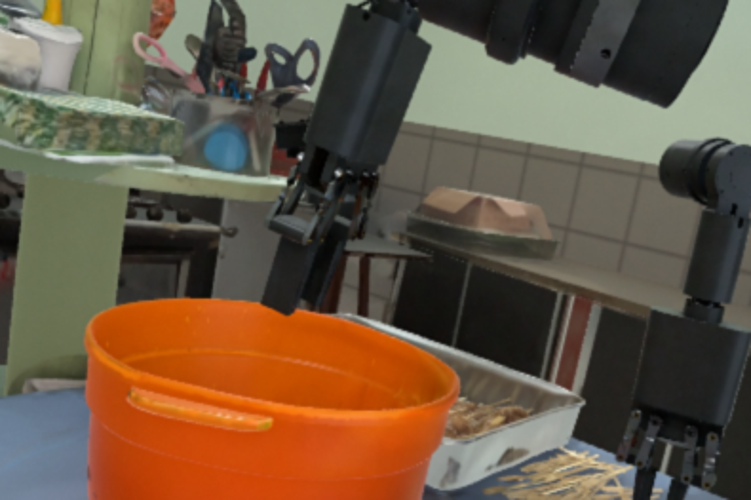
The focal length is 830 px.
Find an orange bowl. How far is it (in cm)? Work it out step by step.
Pixel: (284, 459)
Endpoints: (89, 419), (427, 475)
Span in pixels = sqrt((427 - 89)^2 + (475 - 419)^2) = 343 px
Physical span: about 25.1 cm
Distance from the camera = focal length * physical span / span in pixels = 830 * 25.1 / 343 = 60.7 cm
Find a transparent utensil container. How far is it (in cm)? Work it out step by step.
Pixel: (225, 137)
Endpoints: (195, 146), (250, 146)
Span in pixels = 250 - 195 = 55 px
Physical span: about 6.2 cm
Distance from the camera = focal length * physical span / span in pixels = 830 * 6.2 / 55 = 93.6 cm
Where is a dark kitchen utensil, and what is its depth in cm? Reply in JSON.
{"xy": [225, 59], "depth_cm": 92.6}
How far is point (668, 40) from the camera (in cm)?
30.1
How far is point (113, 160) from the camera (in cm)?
80.5
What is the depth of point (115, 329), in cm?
70.0
